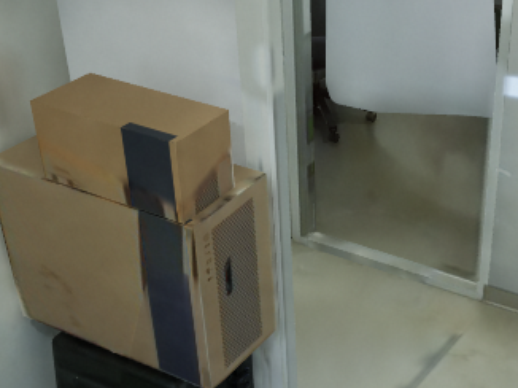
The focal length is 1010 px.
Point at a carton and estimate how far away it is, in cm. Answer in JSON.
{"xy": [183, 301], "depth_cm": 270.9}
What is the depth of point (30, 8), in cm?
285.2
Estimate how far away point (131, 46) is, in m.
2.87
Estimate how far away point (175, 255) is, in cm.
262.7
